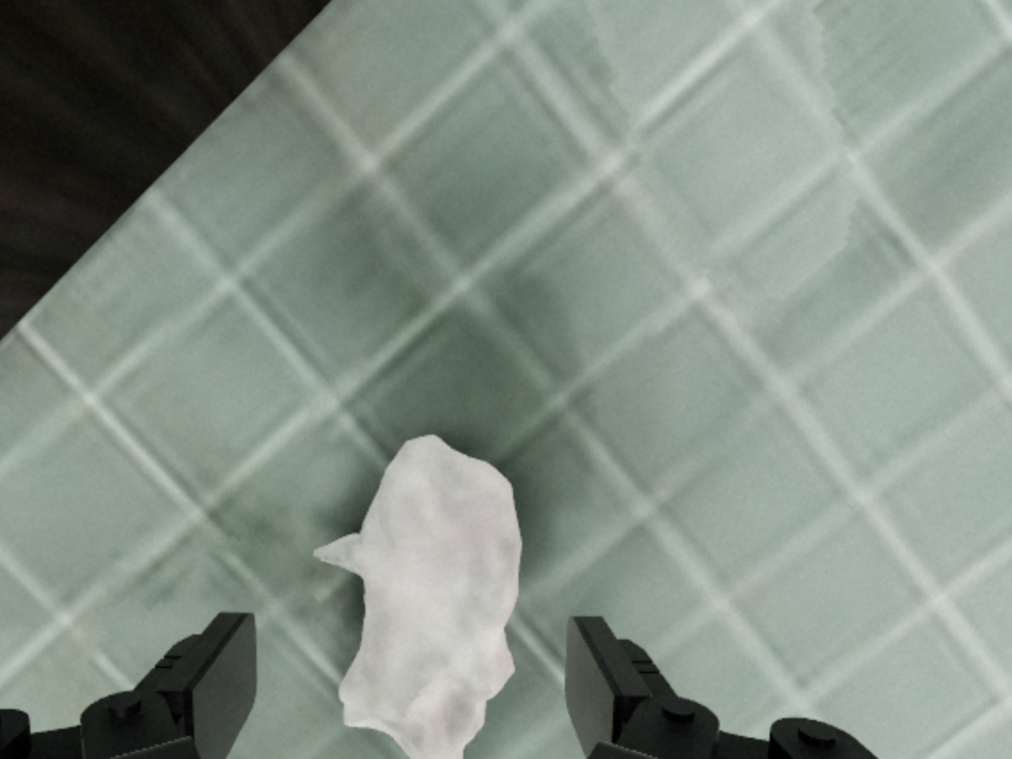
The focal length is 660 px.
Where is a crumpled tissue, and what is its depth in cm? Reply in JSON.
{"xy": [421, 647], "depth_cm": 15.7}
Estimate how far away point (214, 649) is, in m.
0.125
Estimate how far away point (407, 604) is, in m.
0.155
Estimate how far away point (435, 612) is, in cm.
15.4
